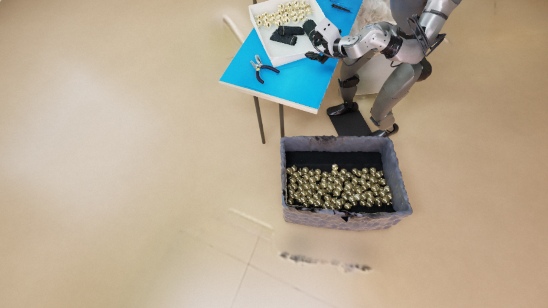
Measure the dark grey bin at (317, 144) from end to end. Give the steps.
Physical size ≈ 54.1 cm
Edge pixels: (281, 185), (403, 181)
Size in pixels = √((403 − 281)² + (185 − 181)²) = 122 px
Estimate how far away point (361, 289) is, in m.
1.300
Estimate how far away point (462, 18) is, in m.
2.208
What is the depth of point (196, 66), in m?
2.132
